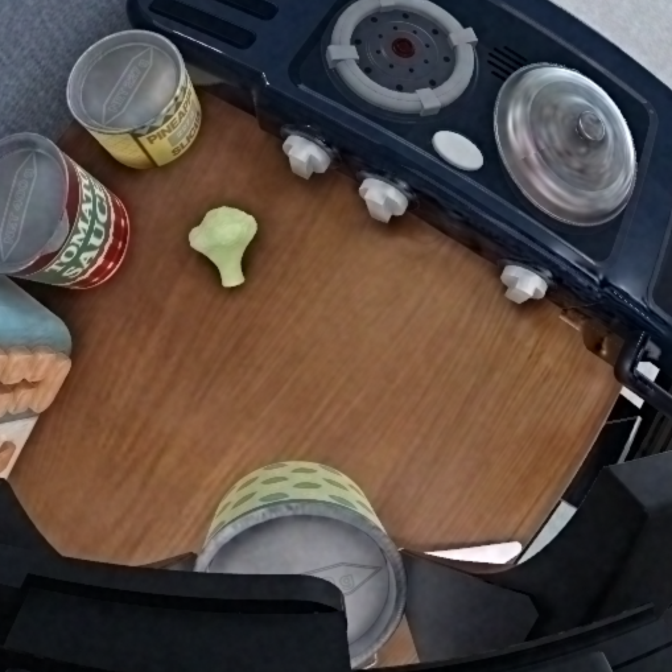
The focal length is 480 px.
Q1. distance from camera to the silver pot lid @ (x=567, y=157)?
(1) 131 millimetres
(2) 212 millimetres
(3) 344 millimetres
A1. (2)

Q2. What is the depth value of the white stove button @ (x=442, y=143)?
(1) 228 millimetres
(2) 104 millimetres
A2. (1)

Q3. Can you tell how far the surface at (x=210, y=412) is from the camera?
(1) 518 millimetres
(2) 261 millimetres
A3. (2)

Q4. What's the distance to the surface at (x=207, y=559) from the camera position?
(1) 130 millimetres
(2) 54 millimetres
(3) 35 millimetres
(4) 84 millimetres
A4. (1)

